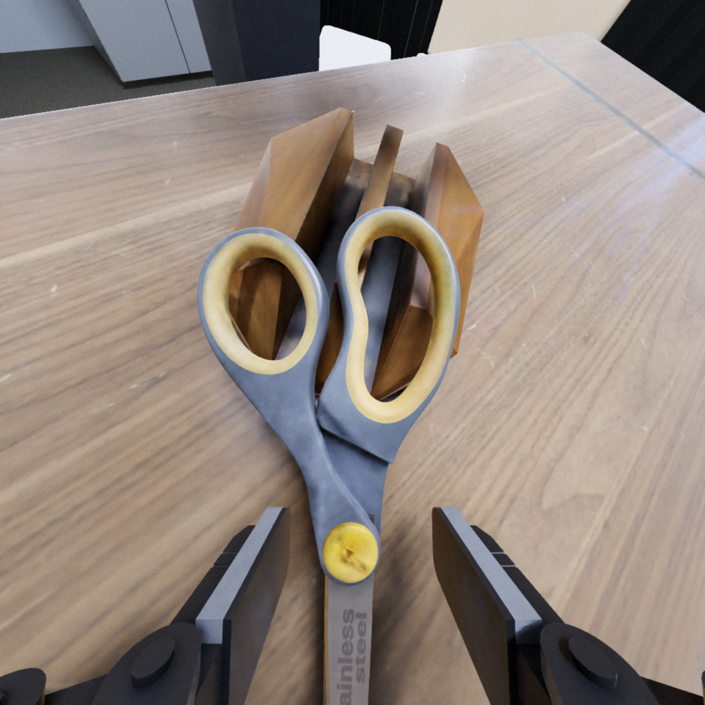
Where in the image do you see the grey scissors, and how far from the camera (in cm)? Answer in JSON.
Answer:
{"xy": [354, 435], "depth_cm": 7.0}

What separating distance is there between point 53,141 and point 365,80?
256 mm

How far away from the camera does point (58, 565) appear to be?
0.080 meters

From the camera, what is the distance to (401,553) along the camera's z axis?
9.8 cm

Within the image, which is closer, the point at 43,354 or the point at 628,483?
the point at 43,354

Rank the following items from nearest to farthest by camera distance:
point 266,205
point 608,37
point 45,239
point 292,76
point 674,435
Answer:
1. point 266,205
2. point 45,239
3. point 674,435
4. point 292,76
5. point 608,37

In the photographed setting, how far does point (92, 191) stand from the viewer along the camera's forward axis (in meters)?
0.133

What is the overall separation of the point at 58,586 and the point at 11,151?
22.8 centimetres

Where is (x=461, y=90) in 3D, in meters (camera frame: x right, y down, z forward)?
(0.121, -0.291, 0.252)

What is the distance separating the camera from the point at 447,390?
12.7 cm

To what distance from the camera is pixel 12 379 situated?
0.315ft

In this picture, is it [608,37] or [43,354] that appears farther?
[608,37]

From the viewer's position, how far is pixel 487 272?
6.43 inches

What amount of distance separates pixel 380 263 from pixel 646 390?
0.641 feet

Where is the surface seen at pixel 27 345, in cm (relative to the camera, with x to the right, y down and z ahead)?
(-14.5, -0.3, 10.1)

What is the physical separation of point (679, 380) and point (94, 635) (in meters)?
0.334

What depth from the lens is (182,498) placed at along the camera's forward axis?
0.302 feet

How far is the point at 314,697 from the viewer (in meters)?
0.080
